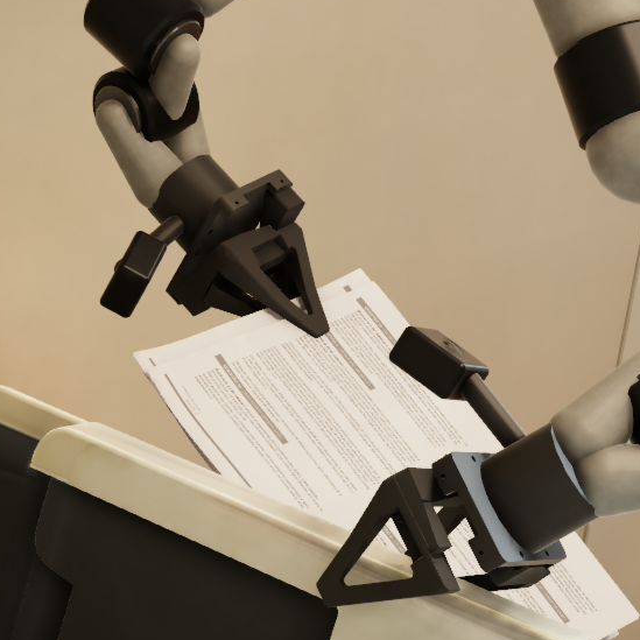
Would you say point (457,586) is behind the white printed page at (152,358), depth-wise, from the camera's view? (Y/N) -> N
Camera-wise, point (201,258) or point (454,513), which is closer? Answer in a sentence. -> Measured from the camera, the closer of point (201,258) and point (454,513) is point (454,513).
What's nearer the camera in this picture, point (265,279) or point (471,604)? Answer in a sentence. -> Checking point (265,279) against point (471,604), the one with less depth is point (471,604).
Point (265,279) from point (577,12), distance? A rough figure will do. Tell me briefly. -> The distance separating point (265,279) and point (577,12) is roughly 1 foot.
Where along the depth axis is point (370,428), counting from the camera? A rough figure will do. Tell me briefly. -> The camera's distance to point (370,428) comes out to 6 feet.
Could you estimate how far point (577,12) is from the camera? A rough figure will do. Answer in a sentence. -> Seen from the camera, point (577,12) lies at a depth of 7 feet.
